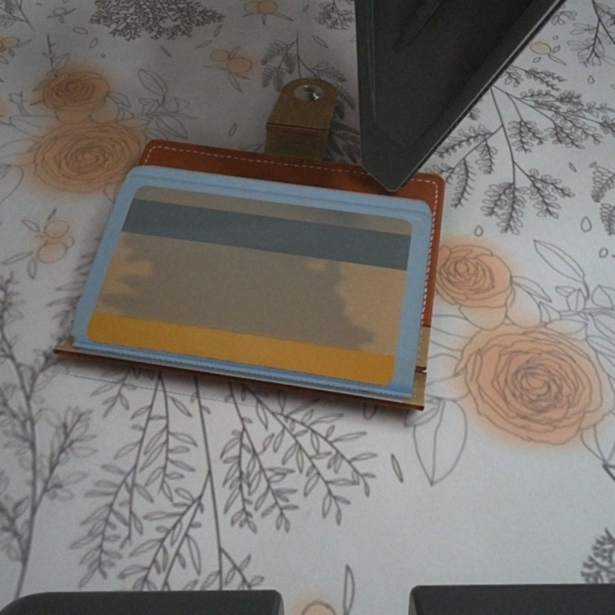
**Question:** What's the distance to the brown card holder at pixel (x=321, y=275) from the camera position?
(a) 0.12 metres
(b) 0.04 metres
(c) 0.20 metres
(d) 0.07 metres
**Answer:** (c)

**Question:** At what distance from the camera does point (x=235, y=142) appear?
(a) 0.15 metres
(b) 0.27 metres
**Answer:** (b)

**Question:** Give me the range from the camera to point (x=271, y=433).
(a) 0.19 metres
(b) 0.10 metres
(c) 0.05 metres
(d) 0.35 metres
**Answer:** (a)

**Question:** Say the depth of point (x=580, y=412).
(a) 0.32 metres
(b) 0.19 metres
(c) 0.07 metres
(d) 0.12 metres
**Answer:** (b)

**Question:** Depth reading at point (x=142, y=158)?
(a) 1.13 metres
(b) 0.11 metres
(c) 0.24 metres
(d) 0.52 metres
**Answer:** (c)

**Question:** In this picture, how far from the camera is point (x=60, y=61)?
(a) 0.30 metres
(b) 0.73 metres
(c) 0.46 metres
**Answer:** (a)

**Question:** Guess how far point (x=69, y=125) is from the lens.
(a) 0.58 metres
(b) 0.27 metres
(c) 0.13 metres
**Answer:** (b)

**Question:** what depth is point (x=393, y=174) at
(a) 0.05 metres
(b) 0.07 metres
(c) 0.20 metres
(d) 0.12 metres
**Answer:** (c)

